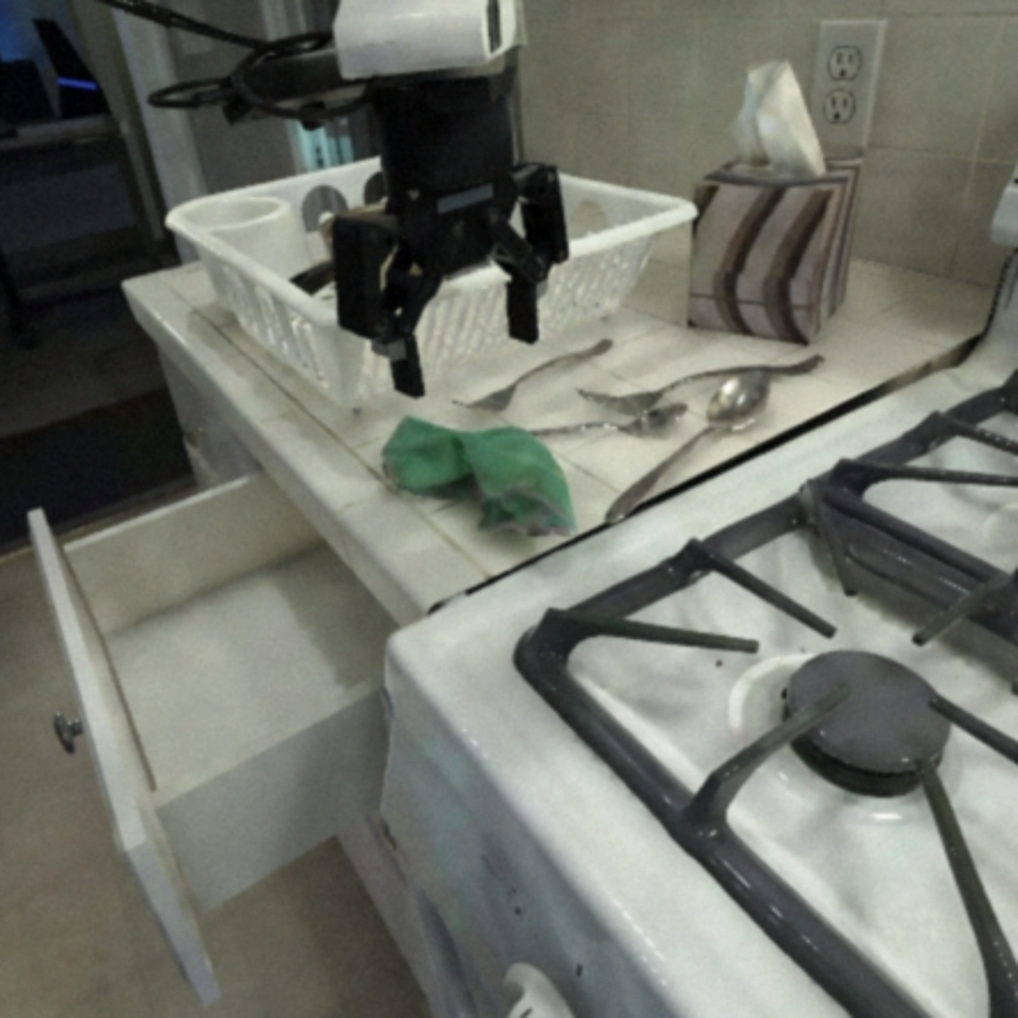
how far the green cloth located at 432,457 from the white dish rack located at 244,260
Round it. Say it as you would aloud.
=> Ten inches.
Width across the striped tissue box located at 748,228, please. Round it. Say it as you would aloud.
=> Six inches.
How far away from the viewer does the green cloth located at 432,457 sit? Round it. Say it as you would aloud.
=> Twenty-one inches.
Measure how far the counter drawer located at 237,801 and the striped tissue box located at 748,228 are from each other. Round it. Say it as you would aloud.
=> Twenty-two inches.
